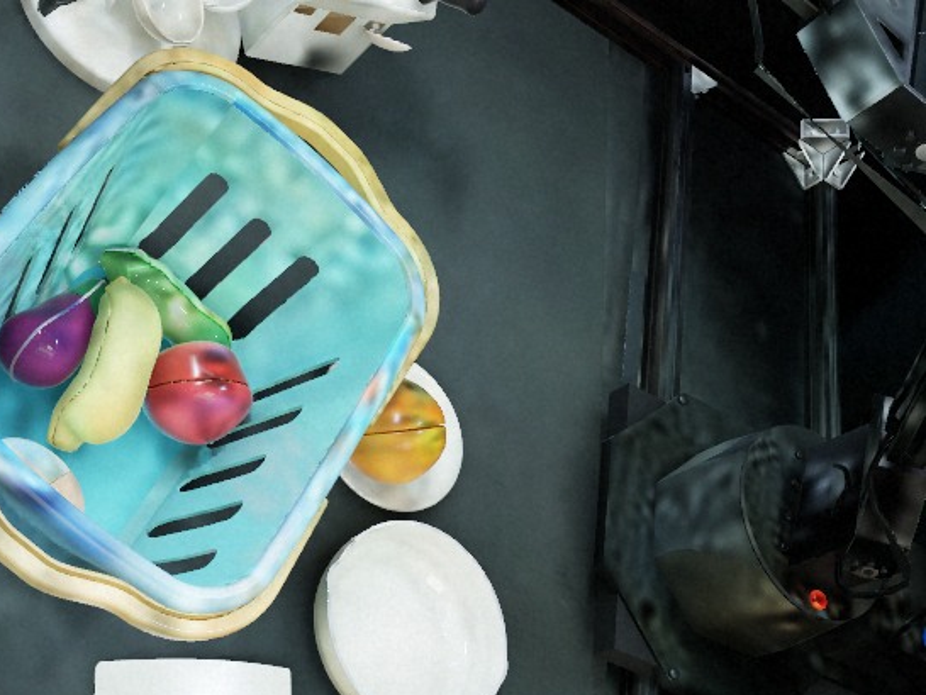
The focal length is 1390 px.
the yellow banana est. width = 3.3 cm
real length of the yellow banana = 8.1 cm
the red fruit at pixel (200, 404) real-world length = 5.3 cm
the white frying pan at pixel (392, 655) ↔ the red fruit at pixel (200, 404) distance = 18.4 cm
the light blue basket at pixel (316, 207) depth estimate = 69.5 cm
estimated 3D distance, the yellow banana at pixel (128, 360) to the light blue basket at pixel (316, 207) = 12.0 cm
